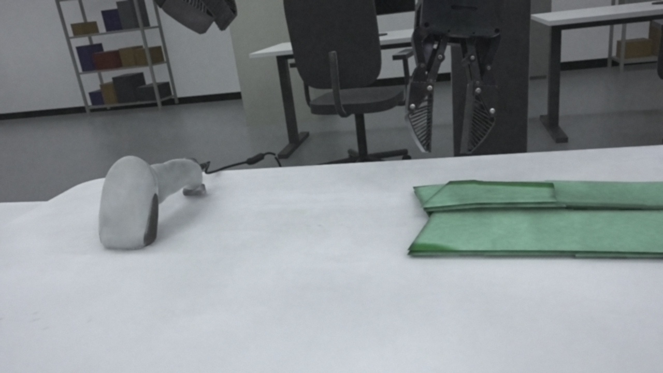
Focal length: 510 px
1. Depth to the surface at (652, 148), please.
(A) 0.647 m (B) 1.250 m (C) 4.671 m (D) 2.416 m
(A) 0.647 m
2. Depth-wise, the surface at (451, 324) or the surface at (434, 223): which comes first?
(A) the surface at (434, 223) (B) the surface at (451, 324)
(B) the surface at (451, 324)
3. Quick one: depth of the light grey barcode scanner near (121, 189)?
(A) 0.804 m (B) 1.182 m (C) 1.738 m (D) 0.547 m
(D) 0.547 m
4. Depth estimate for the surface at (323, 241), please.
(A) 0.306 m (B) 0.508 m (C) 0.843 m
(B) 0.508 m
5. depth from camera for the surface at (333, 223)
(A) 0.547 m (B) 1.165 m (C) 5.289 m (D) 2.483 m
(A) 0.547 m
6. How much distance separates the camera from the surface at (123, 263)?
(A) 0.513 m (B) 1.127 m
(A) 0.513 m
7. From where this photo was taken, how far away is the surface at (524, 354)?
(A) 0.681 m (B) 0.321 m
(B) 0.321 m
